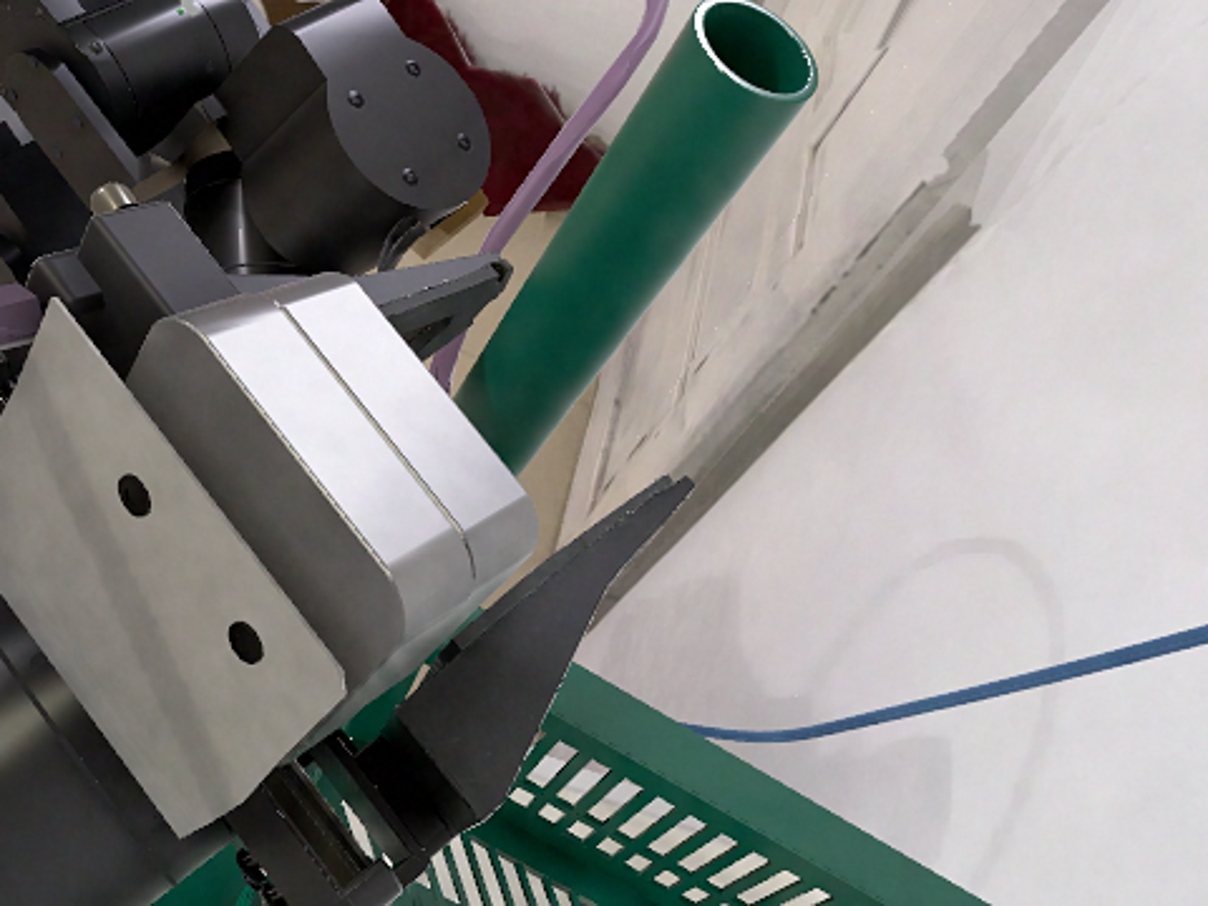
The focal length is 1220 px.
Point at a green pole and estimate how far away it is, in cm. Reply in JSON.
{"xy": [660, 174], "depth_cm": 18.0}
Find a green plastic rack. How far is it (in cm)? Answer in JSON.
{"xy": [678, 758], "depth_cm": 32.5}
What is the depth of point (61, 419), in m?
0.134
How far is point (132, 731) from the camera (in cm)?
15.2
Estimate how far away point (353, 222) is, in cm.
36.8
